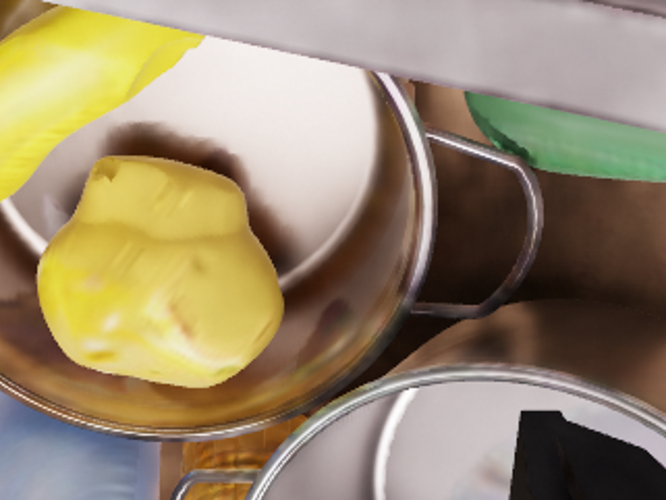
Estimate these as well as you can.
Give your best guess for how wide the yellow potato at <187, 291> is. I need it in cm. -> approx. 4 cm
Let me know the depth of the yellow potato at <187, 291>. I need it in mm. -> approx. 216 mm
